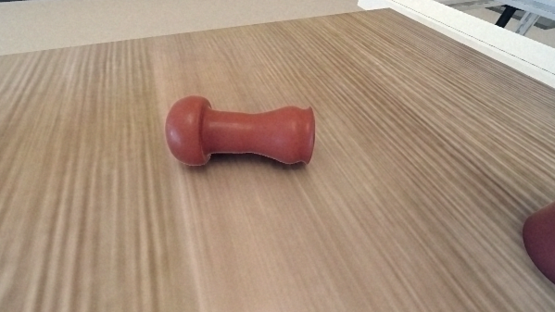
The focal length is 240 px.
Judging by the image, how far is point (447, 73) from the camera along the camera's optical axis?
0.16m

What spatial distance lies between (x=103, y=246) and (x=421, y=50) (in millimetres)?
228

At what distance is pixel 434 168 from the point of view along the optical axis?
10.7 centimetres

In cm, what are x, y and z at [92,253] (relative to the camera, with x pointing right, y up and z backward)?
(-6.0, -3.2, -7.9)

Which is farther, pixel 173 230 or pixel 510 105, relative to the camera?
pixel 510 105

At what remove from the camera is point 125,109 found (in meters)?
0.13

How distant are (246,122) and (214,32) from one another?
5.57 inches

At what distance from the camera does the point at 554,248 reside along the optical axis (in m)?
0.07

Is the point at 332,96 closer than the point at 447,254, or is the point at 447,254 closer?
the point at 447,254

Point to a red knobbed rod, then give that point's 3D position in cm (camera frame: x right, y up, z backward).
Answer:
[279,134], at (0.1, 0.8, -9.0)

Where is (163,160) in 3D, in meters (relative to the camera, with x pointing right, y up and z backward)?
(-0.050, -0.002, -0.106)

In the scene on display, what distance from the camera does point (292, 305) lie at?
71mm

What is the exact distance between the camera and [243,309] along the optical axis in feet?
0.23

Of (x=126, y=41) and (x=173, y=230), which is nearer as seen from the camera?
(x=173, y=230)

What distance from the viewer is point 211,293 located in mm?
73

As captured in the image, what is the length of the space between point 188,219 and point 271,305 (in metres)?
0.04

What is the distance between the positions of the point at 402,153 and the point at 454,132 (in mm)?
36

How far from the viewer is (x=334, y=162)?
4.24 inches
